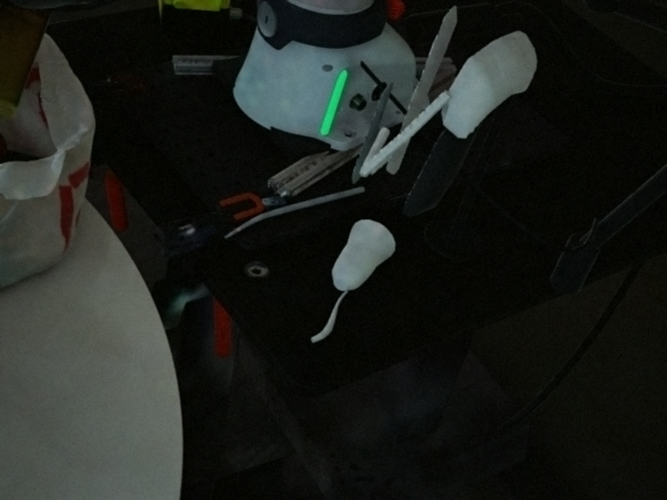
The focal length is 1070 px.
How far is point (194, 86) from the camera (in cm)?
118.0
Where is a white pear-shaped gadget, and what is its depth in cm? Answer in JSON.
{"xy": [348, 270], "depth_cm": 99.8}
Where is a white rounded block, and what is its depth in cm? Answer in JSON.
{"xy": [478, 99], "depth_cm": 90.4}
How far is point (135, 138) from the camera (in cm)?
113.3
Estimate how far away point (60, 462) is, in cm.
82.7
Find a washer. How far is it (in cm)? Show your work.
Position in the image: (262, 267)
Endpoints: (243, 271), (269, 271)
Span in the image = 269 - 243 = 26 px
Physical span: about 2.5 cm
Depth = focal length * physical span / span in the image = 1070 * 2.5 / 26 = 102.9 cm
